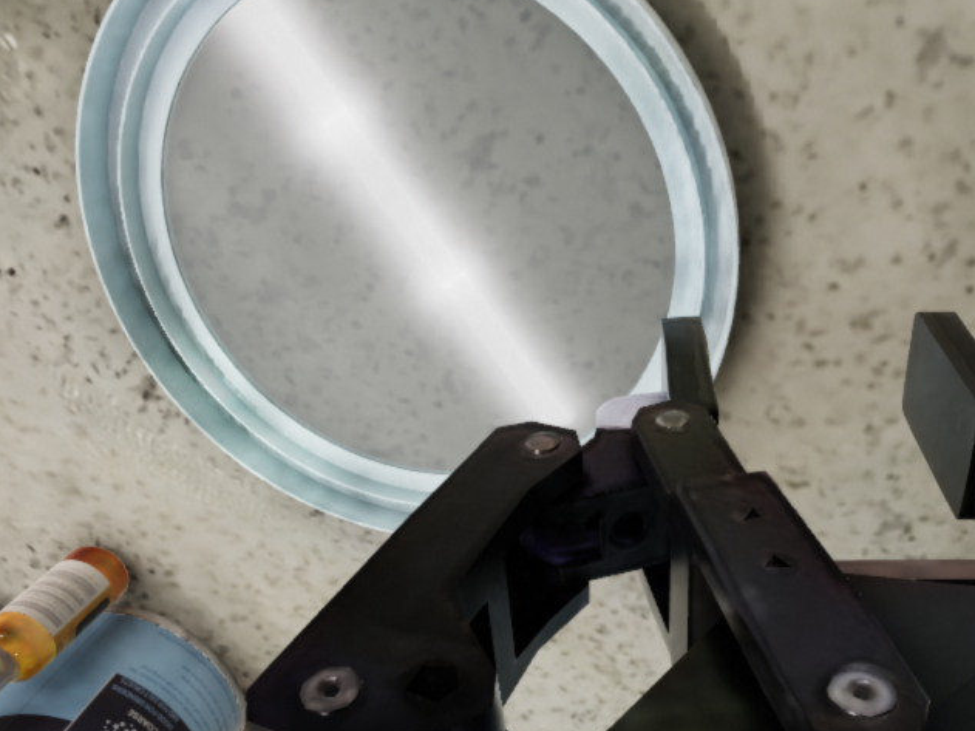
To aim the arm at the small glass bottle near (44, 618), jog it 22.9 cm to the left and 13.4 cm down.
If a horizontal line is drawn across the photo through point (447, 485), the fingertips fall above it.
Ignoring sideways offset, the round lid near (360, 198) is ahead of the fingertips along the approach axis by 9.4 cm.
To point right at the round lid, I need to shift 10.9 cm to the left and 0.3 cm up.
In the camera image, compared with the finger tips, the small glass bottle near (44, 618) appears lower.
